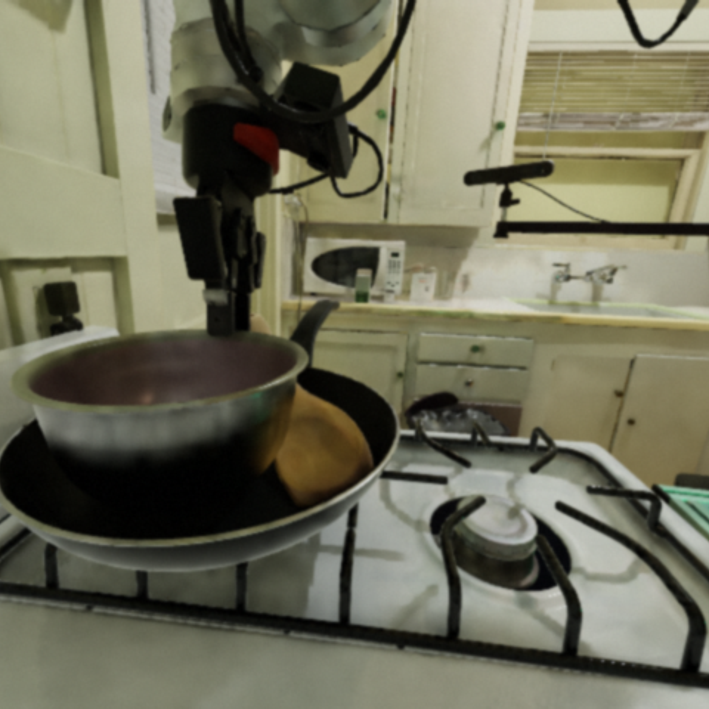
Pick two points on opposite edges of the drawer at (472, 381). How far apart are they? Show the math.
Physical span ≈ 45.1 cm
Edges: (415, 378), (525, 385)
Span in pixels = √((525 − 415)² + (385 − 378)²) = 110 px
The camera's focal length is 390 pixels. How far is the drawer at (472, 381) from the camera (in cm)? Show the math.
Distance from the camera = focal length × physical span / span in pixels = 390 × 45.1 / 110 = 159.9 cm
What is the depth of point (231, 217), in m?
0.311
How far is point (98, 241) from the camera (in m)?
0.465
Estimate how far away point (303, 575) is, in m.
0.269
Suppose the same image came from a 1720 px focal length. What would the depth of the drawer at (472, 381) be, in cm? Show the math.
Distance from the camera = focal length × physical span / span in pixels = 1720 × 45.1 / 110 = 705.2 cm
